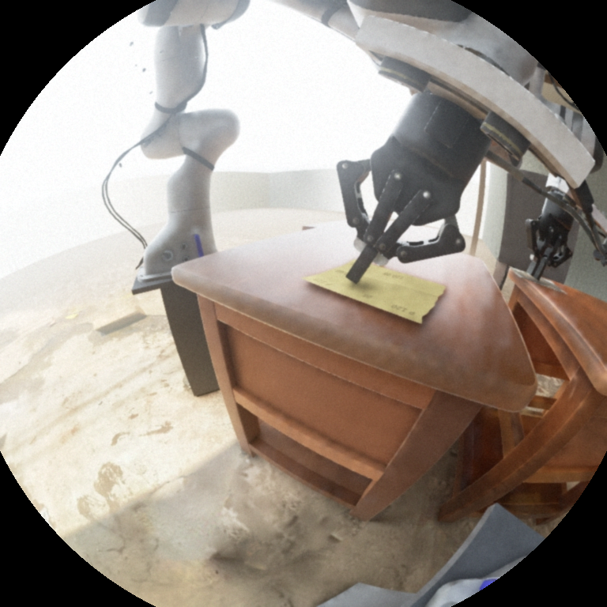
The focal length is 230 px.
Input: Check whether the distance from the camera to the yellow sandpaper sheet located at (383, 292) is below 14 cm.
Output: No.
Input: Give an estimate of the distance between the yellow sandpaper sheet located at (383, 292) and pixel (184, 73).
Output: ~53.9 cm.
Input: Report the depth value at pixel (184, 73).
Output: ~24.9 cm.
